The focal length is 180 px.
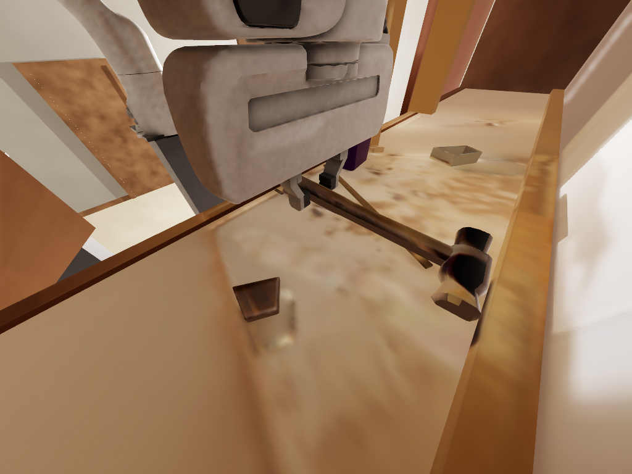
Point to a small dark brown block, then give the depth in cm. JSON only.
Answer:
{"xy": [253, 298], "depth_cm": 18.1}

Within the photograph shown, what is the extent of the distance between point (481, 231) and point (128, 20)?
810 millimetres

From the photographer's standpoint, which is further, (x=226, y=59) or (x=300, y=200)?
(x=300, y=200)

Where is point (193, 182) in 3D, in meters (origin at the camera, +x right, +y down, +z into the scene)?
(-0.440, -0.194, 0.663)

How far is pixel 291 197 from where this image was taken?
0.19 m

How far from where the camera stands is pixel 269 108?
107 millimetres

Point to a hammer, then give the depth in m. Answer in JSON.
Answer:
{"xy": [458, 269], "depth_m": 0.122}

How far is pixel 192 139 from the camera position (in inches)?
3.83

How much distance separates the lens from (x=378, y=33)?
0.10m

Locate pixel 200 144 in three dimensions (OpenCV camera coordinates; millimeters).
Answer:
(-59, -47, 94)

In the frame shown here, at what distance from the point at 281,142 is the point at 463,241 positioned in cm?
15.2

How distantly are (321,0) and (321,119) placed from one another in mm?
60

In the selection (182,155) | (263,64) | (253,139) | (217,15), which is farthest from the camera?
(182,155)

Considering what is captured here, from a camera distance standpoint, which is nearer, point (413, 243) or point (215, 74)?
point (215, 74)

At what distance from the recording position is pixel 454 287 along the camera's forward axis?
0.378 feet

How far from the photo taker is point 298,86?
111 millimetres

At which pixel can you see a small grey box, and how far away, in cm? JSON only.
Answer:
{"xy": [440, 153], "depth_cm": 37.3}

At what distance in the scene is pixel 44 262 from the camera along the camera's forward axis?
338 millimetres

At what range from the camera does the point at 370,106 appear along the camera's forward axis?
17.6 cm
